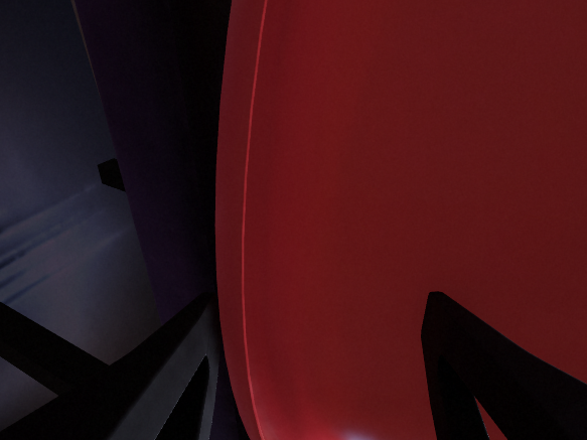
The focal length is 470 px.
The distance between the lens and the spot at (493, 256) is 0.100 m.
The spot at (260, 223) lies at a distance from the spot at (472, 274) of about 0.050 m.
The spot at (472, 274) appears at a camera distance of 0.103 m.
The distance from the spot at (493, 256) to the spot at (311, 37) is 0.059 m.
The spot at (331, 246) lies at a distance from the spot at (445, 86) of about 0.041 m.
Seen from the camera, the spot at (445, 86) lies at a depth of 0.096 m.
The spot at (260, 223) lies at roughly 0.112 m from the camera.
The distance between the lens and the spot at (476, 202) is 0.098 m.
